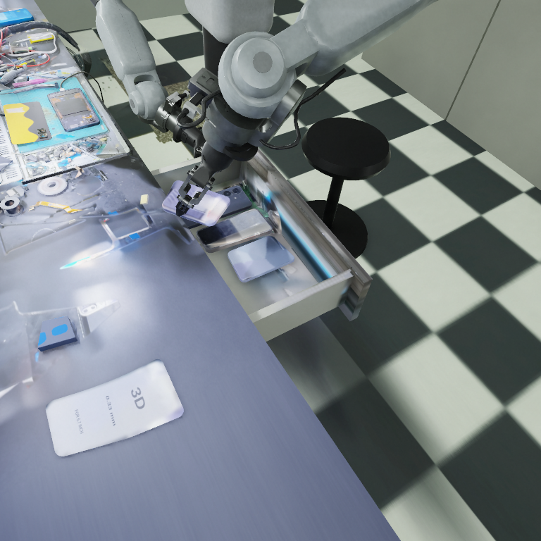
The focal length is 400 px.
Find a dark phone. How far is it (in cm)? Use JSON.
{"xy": [229, 227], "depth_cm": 91.1}
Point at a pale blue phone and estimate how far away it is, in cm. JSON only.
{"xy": [254, 253], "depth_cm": 87.2}
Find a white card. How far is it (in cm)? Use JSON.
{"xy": [136, 401], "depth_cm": 54.7}
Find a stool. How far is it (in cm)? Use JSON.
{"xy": [361, 158], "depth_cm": 148.1}
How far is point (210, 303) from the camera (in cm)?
65.1
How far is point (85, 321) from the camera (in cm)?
61.7
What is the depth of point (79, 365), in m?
0.574
